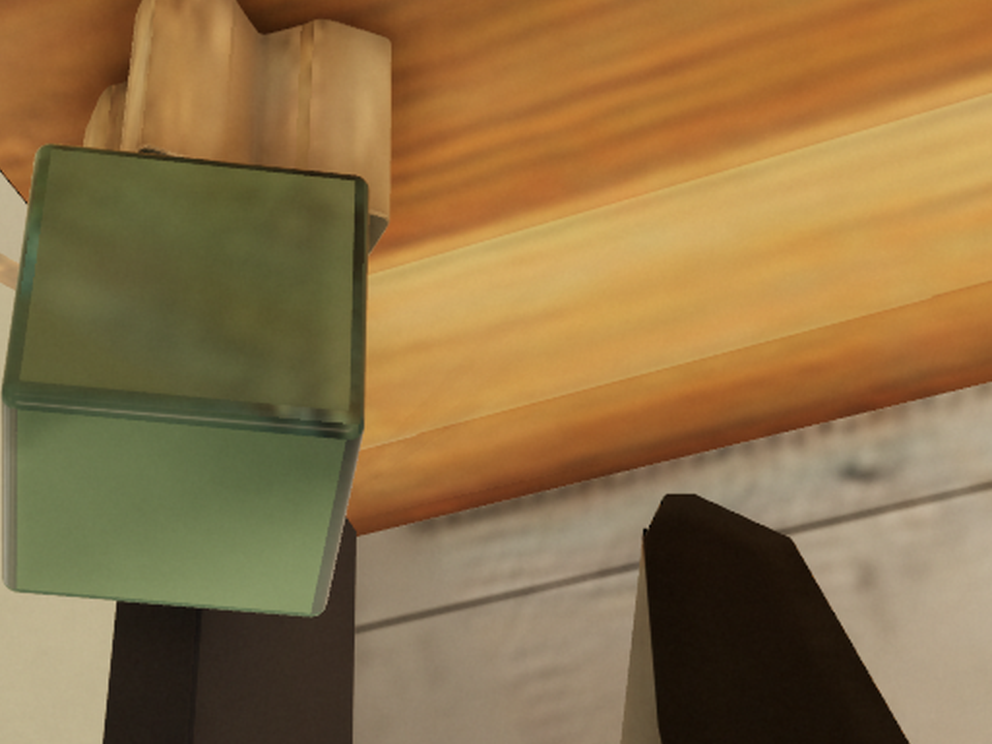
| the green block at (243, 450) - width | 1.2 inches |
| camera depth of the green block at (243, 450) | 7.0 inches |
